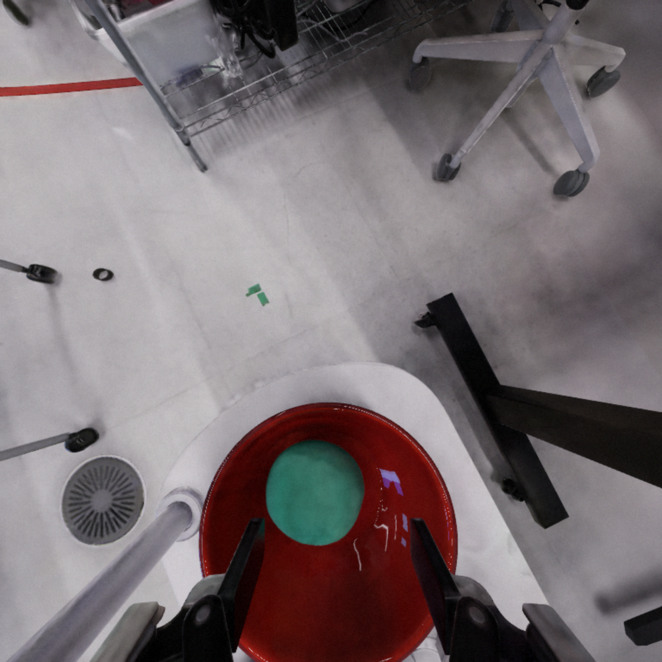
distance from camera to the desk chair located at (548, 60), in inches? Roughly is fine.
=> 23 in, roughly.
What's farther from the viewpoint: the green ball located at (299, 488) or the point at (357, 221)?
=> The point at (357, 221) is deeper.
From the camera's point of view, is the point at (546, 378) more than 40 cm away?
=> yes
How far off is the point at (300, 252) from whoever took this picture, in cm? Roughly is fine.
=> Roughly 70 cm from the viewpoint.
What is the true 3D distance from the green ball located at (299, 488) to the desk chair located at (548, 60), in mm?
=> I'd say 1076 mm.
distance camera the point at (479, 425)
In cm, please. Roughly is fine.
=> I'd say 63 cm.
